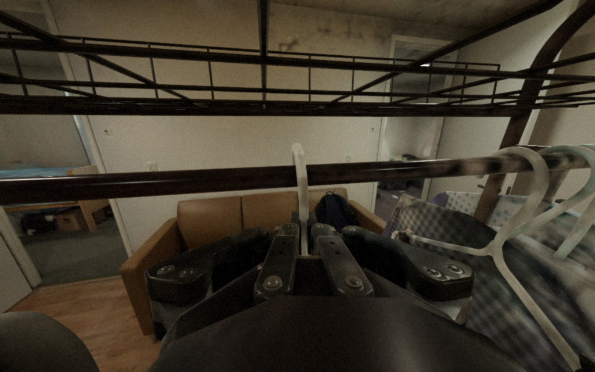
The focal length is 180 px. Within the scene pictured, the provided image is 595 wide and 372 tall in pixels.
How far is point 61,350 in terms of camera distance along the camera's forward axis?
0.337m

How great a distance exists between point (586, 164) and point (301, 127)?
1.815 metres

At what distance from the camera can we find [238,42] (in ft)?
5.071

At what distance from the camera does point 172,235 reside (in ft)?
5.062

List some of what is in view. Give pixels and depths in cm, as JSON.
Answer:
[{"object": "clothes rack", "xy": [150, 104], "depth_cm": 18.3}]

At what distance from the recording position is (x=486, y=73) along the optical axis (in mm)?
71

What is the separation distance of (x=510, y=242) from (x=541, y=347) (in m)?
0.109

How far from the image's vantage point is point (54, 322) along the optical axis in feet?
1.115

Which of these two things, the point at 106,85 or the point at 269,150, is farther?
the point at 269,150

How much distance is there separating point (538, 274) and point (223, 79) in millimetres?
1999

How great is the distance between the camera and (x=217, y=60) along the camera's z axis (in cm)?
5.4

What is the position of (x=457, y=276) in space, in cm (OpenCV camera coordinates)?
(5.8, 3.3, 6.4)

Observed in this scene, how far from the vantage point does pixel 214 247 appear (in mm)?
85

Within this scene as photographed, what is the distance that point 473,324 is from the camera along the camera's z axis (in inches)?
10.11

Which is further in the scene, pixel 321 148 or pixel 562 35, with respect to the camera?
pixel 321 148

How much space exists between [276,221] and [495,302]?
1.686 metres

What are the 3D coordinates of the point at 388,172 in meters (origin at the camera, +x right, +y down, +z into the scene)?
(0.072, -0.010, 0.139)
